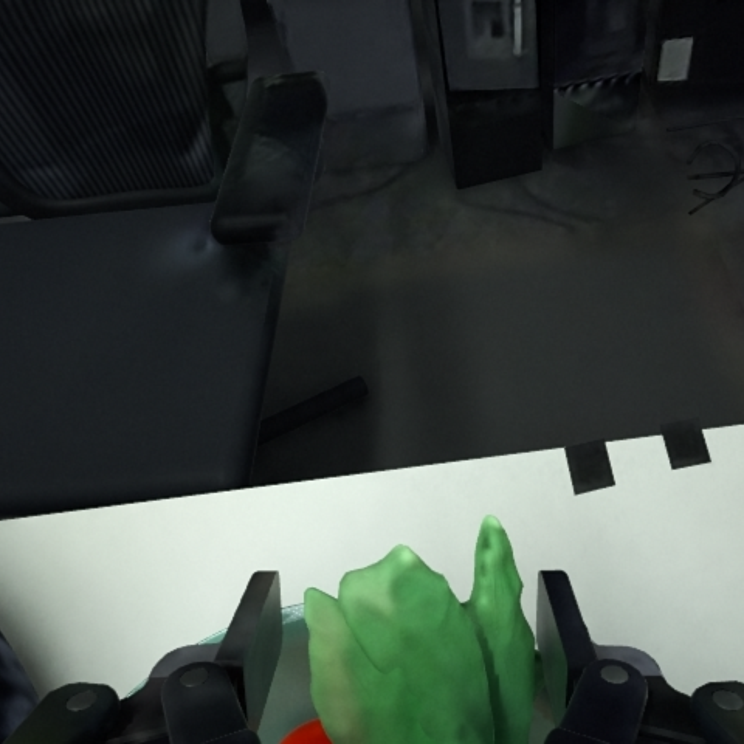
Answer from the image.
Looking down the gripper's axis, the fingertips are behind the point at (625, 529) by 4.3 inches.
From the fingertips, the distance to the point at (2, 693) comes to 6.5 inches.
Compared with the fingertips, the point at (625, 529) sits off to the side by 3.4 inches to the right.
